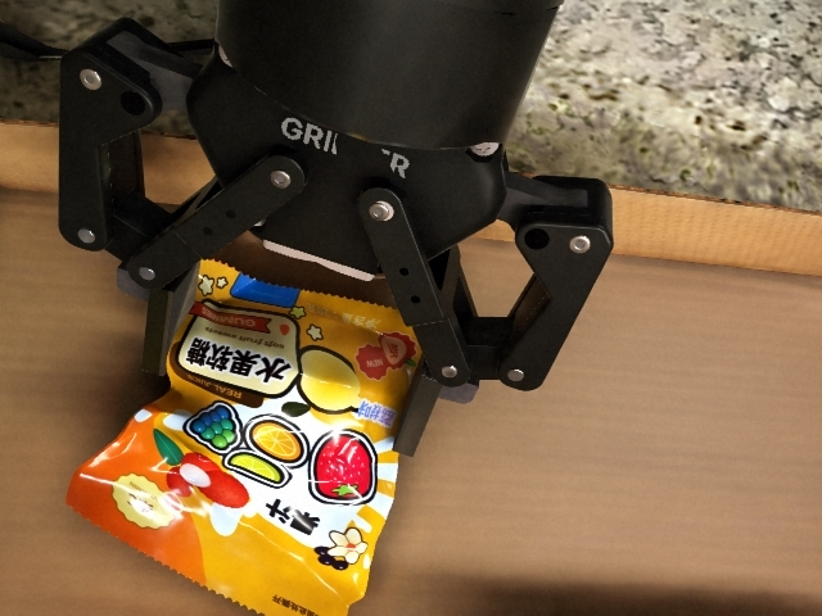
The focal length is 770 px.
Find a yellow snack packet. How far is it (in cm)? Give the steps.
Location: (280, 419)
Endpoints: (202, 586), (293, 288)
Size in the image = sqrt((293 - 202)**2 + (586 - 288)**2) = 312 px
Real size ~ 10.0 cm
Depth = focal length * real size / size in the image = 770 * 10.0 / 312 = 24.7 cm
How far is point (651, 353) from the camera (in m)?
0.31
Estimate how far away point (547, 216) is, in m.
0.19
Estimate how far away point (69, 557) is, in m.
0.24
